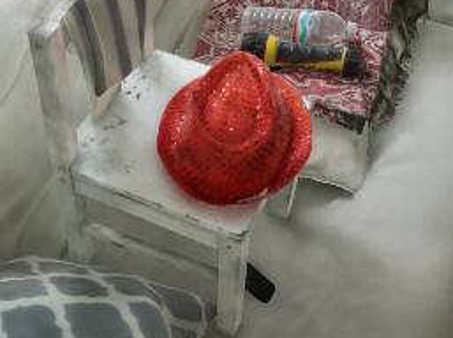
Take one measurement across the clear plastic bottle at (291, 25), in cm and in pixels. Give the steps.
Real span ≈ 17.7 cm
Edges: (241, 22), (345, 30)
Span in pixels = √((345 − 241)² + (30 − 22)²) = 104 px
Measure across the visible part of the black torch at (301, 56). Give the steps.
Real span ≈ 17.2 cm
Edges: (241, 45), (343, 65)
Span in pixels = √((343 − 241)² + (65 − 45)²) = 104 px
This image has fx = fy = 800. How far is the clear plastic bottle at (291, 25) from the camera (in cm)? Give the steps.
Distance from the camera = focal length × real span / span in pixels = 800 × 17.7 / 104 = 136.2 cm
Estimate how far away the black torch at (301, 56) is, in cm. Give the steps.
Distance from the camera = focal length × real span / span in pixels = 800 × 17.2 / 104 = 132.3 cm
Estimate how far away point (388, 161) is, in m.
1.304
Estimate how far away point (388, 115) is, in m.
1.353
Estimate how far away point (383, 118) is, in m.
1.353
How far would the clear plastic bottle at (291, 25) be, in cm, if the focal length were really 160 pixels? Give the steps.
Distance from the camera = focal length × real span / span in pixels = 160 × 17.7 / 104 = 27.2 cm
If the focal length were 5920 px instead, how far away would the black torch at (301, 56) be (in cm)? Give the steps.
Distance from the camera = focal length × real span / span in pixels = 5920 × 17.2 / 104 = 979.1 cm
